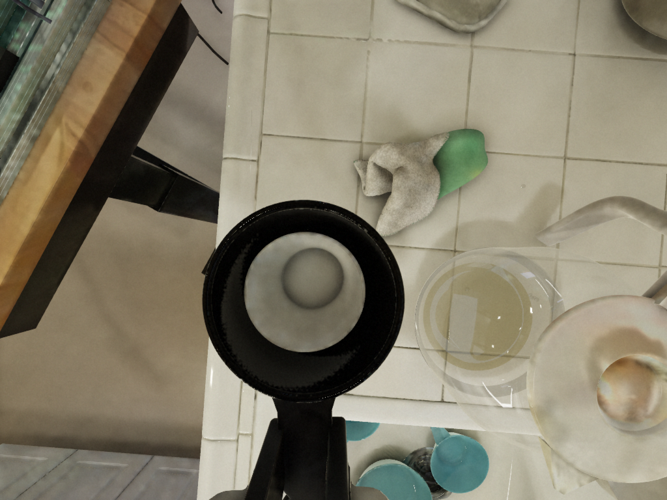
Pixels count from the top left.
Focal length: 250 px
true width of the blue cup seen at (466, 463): 100 millimetres
